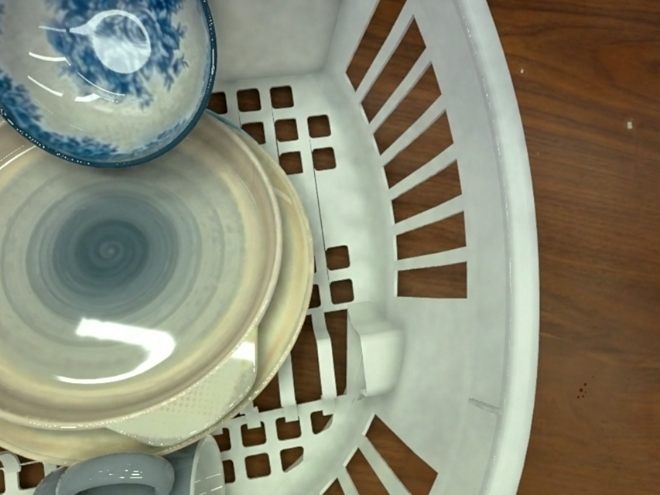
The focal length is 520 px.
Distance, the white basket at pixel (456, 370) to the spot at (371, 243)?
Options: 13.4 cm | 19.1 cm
13.4 cm
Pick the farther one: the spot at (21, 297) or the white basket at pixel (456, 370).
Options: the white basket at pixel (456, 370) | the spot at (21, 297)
the spot at (21, 297)
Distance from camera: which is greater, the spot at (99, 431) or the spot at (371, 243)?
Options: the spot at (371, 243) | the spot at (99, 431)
the spot at (371, 243)
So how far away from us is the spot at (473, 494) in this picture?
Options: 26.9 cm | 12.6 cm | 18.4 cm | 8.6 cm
18.4 cm
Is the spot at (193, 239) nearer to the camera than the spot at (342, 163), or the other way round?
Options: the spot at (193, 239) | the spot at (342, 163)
the spot at (193, 239)
